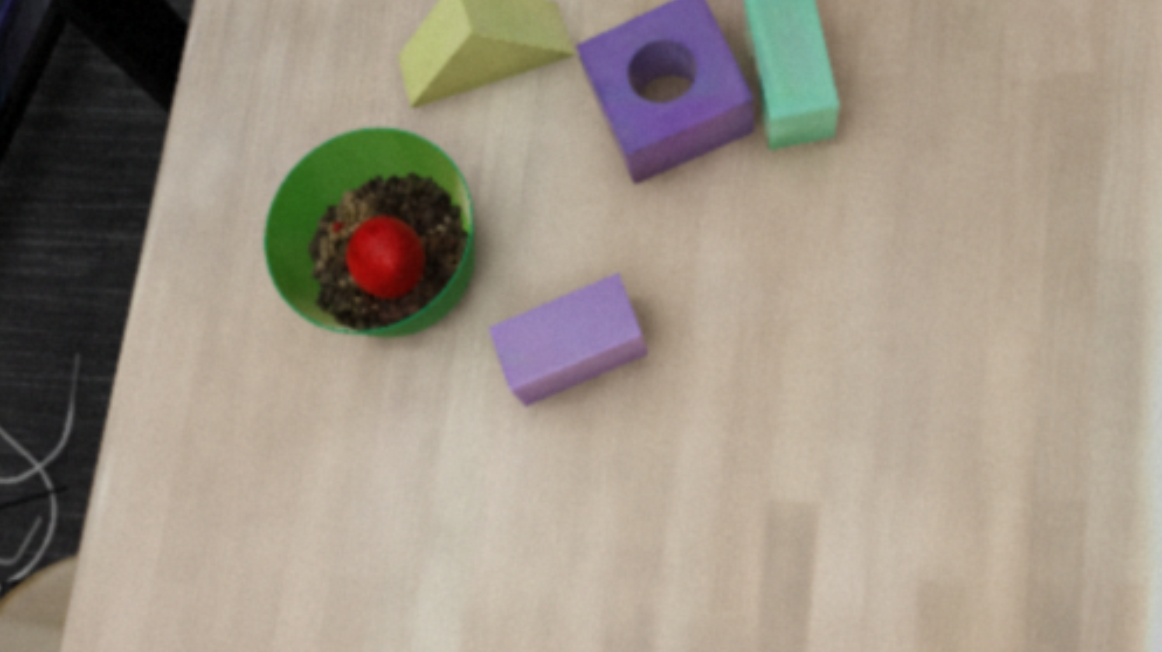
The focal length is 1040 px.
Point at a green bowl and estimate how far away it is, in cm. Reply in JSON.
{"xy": [286, 262], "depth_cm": 58.9}
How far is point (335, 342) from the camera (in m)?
0.612
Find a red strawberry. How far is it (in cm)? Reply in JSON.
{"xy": [396, 246], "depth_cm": 56.0}
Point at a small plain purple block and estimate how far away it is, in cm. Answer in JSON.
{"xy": [604, 326], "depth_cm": 55.0}
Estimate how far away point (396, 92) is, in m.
0.638
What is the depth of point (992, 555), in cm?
53.3
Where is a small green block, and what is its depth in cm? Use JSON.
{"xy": [796, 113], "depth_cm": 55.6}
